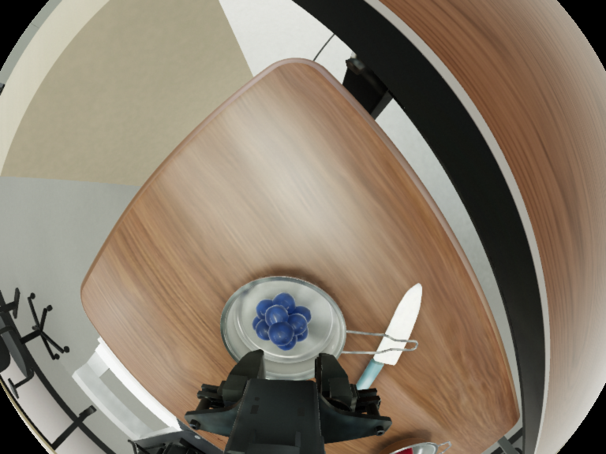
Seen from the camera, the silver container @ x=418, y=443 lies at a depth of seven inches.
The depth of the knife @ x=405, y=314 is seven inches.
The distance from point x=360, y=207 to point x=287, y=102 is four inches.
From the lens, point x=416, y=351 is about eight inches away.
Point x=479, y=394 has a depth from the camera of eight inches.
